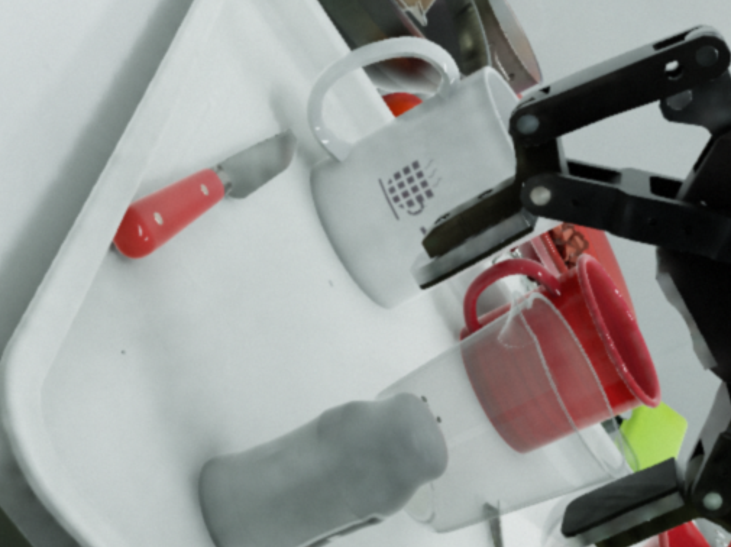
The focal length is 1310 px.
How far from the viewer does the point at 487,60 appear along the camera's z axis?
87.4 centimetres

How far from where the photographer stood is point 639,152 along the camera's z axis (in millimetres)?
1376

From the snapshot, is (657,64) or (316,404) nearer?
(657,64)

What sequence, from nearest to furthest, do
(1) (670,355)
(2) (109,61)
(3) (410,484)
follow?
(3) (410,484)
(2) (109,61)
(1) (670,355)

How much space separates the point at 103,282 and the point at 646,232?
0.556ft

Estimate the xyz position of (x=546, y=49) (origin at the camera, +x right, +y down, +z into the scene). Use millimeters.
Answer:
(177, -218, 1286)

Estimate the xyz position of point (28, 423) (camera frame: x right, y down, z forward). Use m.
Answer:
(-0.076, 0.034, 0.296)

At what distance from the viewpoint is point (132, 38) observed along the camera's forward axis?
532mm

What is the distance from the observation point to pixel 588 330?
26.37 inches

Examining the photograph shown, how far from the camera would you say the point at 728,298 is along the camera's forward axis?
1.151ft

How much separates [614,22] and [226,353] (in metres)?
0.901

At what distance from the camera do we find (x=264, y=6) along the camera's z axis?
67.8 cm

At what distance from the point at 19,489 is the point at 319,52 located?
426 millimetres

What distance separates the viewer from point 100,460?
1.190 ft

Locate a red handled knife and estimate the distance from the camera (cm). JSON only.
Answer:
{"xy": [136, 229], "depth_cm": 42.1}

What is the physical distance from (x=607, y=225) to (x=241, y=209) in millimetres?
217

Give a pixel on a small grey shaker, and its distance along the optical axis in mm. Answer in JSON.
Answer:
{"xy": [303, 486], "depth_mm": 386}

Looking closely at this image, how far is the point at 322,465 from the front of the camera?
1.258 ft

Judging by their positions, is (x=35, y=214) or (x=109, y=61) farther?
(x=109, y=61)
